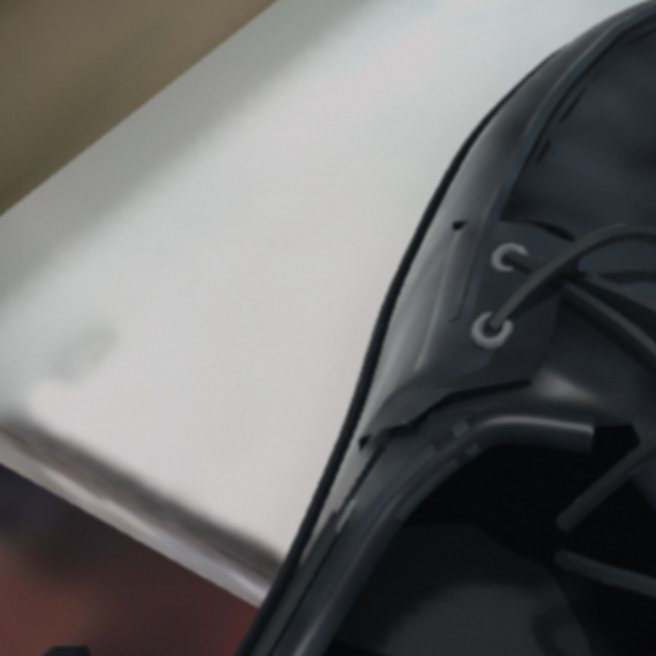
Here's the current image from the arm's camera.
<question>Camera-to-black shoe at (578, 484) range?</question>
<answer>approx. 27.4cm</answer>
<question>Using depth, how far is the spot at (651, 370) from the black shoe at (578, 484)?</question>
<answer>approx. 5.9cm</answer>
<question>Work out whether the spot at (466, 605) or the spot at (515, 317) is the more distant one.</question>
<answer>the spot at (466, 605)</answer>
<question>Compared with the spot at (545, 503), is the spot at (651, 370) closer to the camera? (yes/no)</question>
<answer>yes</answer>
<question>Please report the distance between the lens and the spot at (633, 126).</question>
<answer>approx. 27.3cm</answer>
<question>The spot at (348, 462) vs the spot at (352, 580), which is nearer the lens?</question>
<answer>the spot at (352, 580)</answer>
